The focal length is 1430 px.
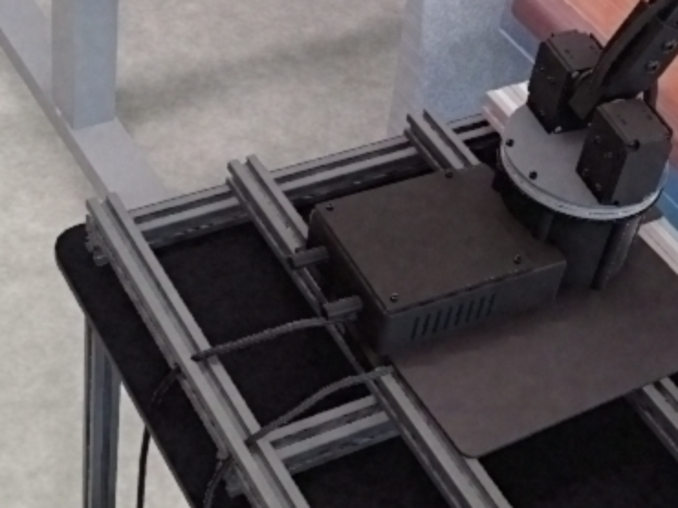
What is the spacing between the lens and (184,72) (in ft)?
6.699

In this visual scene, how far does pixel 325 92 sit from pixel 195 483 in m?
1.342

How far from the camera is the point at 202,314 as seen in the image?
842mm

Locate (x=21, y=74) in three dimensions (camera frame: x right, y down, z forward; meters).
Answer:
(-0.444, -0.251, 1.980)

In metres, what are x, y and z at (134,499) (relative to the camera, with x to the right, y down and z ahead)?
(-0.217, 0.261, 1.524)

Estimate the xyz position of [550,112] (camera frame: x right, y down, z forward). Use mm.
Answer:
(120, -80, 815)

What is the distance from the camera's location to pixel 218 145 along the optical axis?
6.366 ft

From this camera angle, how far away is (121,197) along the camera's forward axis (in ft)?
5.887

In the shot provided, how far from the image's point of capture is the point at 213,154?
1.926 meters

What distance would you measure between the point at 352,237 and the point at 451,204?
67 mm

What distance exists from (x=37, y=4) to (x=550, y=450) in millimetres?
1500

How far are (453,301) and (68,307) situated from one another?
3.287ft

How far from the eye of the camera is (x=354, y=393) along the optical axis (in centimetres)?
81.5

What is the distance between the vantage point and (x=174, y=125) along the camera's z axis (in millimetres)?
1958

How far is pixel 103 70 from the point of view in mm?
1826

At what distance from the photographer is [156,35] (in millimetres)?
2094
